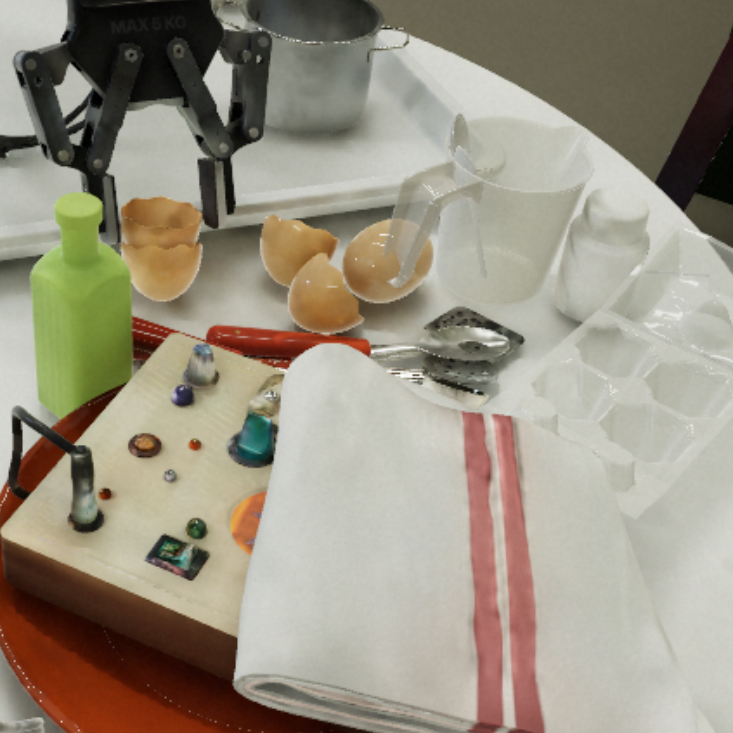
Find the distance between the eggshell at (x=179, y=222) and the camera.
[A] 358 mm
[B] 178 mm
[C] 89 mm
[D] 717 mm
Answer: D
How far off is the white towel at (x=498, y=591) from whoever took this picture?
[A] 489 mm
[B] 243 mm
Answer: A
How much more distant than the spot at pixel (x=503, y=704) is the spot at pixel (x=28, y=434)?
[A] 300 mm
[B] 159 mm
Answer: B
Is the clear plastic egg carton at (x=635, y=361) more distant from the camera than 2000 mm?
[A] Yes
[B] No
Answer: B
If I'm looking through this camera, how far away is the spot at pixel (x=590, y=184)?
[A] 608 mm
[B] 297 mm
[C] 425 mm
[D] 870 mm
Answer: D
What is the depth value of the spot at pixel (x=446, y=314)?
[A] 415 mm
[B] 236 mm
[C] 731 mm
[D] 1285 mm
Answer: C
Give me the depth of the spot at pixel (x=276, y=404).
[A] 813 mm
[B] 1151 mm
[C] 574 mm
Answer: C
